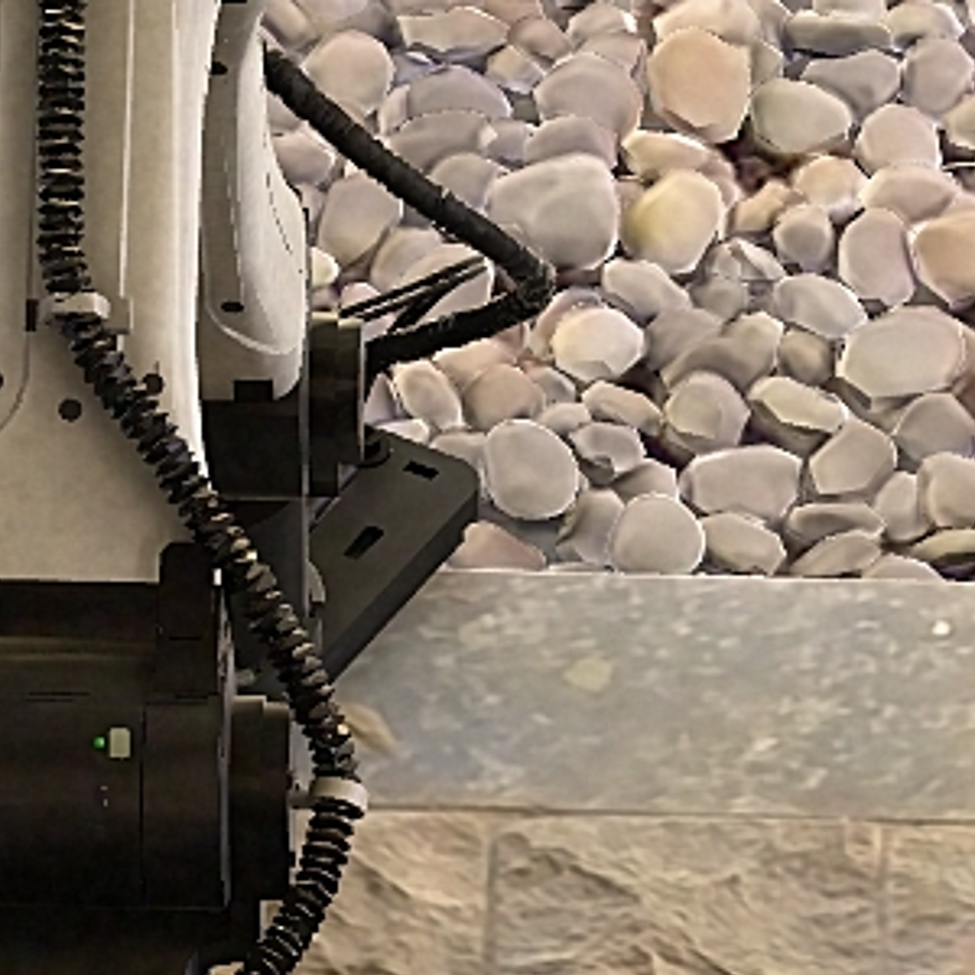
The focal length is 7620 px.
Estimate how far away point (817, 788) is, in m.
2.041
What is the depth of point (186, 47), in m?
1.630
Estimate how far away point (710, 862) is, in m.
2.018
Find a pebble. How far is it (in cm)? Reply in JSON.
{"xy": [531, 472], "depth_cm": 227.4}
